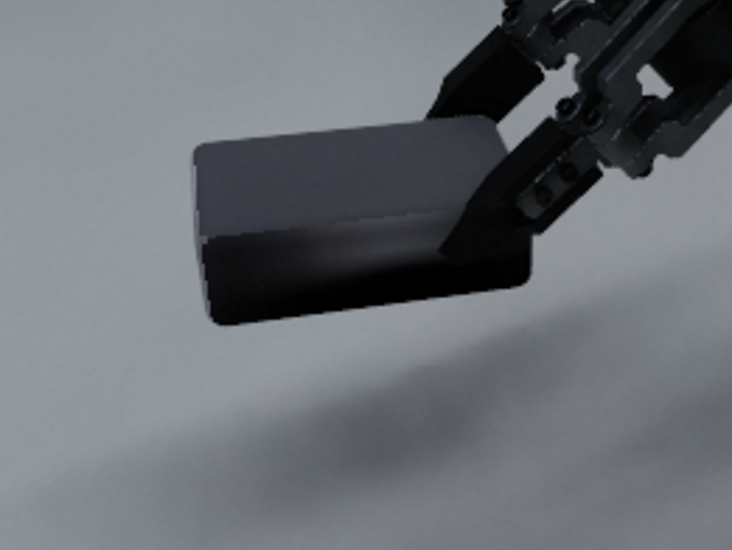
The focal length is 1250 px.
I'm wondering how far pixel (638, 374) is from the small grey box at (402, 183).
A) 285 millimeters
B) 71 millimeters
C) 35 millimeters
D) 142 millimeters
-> D
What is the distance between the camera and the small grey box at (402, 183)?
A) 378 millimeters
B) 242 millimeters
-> A
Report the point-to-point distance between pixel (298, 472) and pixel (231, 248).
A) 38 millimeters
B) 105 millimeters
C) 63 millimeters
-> B
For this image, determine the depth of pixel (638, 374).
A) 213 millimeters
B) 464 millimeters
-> B
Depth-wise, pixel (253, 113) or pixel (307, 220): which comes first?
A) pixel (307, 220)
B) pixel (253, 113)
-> A
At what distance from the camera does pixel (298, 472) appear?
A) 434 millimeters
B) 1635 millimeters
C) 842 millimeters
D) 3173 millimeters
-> A
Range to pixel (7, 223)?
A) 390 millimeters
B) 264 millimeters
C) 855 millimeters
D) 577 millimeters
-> D
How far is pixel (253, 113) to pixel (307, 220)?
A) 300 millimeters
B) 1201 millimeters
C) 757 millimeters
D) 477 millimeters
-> A
